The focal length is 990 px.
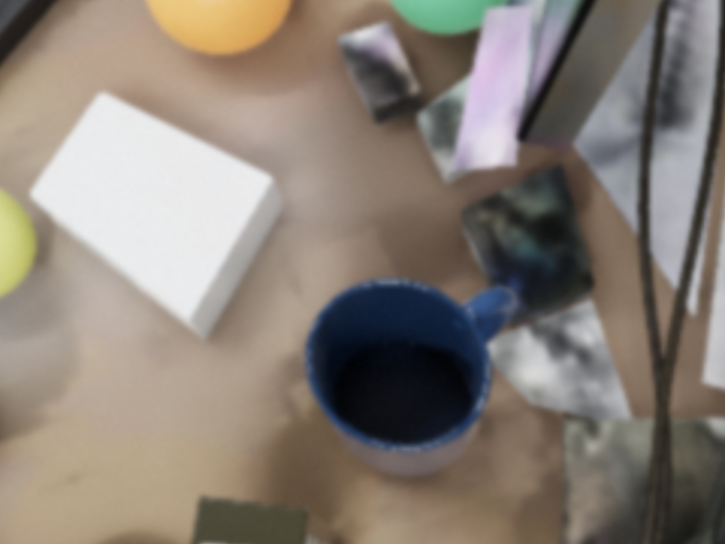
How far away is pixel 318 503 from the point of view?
515 millimetres

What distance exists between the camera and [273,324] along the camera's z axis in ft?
1.794

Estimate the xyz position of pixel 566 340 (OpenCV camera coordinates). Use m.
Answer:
(0.113, 0.037, 0.530)

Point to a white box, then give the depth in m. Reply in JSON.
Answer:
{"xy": [188, 264], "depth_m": 0.519}

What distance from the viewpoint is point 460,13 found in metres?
0.549

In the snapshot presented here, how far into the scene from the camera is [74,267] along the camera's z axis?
1.852ft

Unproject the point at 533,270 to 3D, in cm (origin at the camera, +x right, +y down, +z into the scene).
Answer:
(9.3, -0.1, 52.3)

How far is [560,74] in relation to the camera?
386 mm

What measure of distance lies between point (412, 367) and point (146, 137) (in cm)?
18.5

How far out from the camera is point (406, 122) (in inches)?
22.87

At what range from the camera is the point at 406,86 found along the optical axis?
0.565 meters

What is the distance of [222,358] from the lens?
1.780 ft

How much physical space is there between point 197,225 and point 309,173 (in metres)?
0.079
